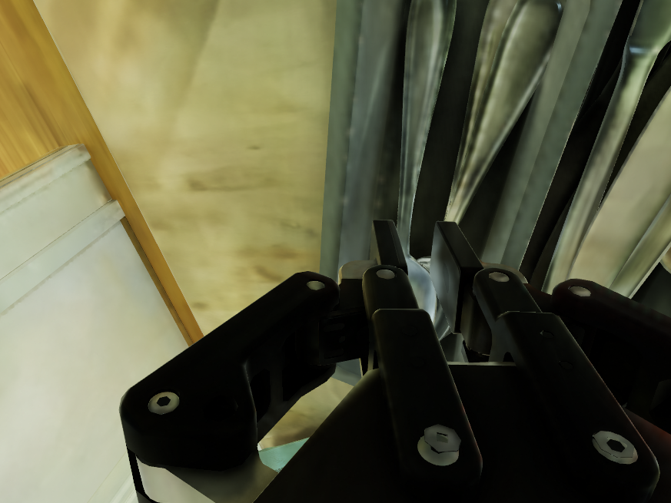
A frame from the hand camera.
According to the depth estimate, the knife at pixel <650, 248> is 166 mm from the camera.
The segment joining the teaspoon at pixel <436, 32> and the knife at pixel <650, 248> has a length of 103 mm.
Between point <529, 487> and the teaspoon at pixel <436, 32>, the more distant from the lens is the teaspoon at pixel <436, 32>.
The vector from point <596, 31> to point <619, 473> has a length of 106 mm.
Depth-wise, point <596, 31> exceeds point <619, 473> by 55 mm.
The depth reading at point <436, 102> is 188 mm.
